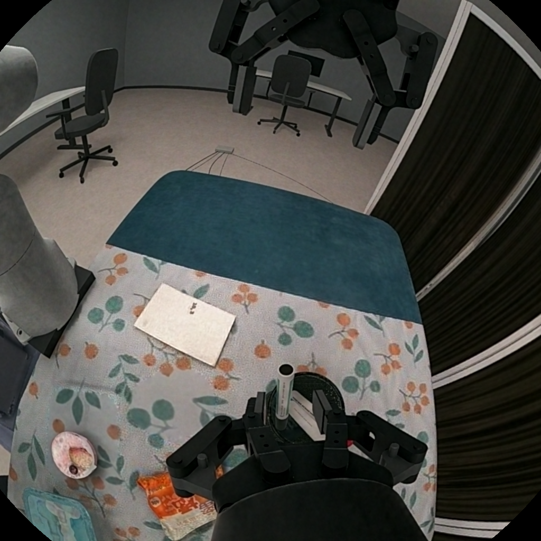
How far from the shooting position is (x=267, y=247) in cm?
49.3

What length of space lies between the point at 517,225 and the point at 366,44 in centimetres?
92.3

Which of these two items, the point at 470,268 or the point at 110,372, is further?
the point at 470,268

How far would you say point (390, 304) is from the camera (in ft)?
1.546

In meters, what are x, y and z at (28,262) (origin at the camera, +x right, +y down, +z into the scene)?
(-0.310, -0.010, 0.195)

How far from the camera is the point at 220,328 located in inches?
14.12

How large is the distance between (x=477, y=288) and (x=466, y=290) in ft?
0.231

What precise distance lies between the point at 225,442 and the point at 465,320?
0.883 meters

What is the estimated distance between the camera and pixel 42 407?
19.9cm

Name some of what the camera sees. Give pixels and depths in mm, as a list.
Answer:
- black capped marker (285, 378): 203 mm
- pink round container (74, 451): 161 mm
- white card (198, 322): 357 mm

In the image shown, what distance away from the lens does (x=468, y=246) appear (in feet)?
2.582

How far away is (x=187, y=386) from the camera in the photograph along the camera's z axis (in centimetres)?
29.5

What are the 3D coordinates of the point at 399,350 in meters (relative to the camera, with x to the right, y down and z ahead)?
(0.251, 0.155, 0.402)

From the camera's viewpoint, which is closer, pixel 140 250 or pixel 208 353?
pixel 208 353

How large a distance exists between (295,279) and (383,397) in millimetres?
274

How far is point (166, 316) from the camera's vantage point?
0.349 meters

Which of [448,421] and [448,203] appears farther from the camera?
[448,203]

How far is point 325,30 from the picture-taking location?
9.1cm
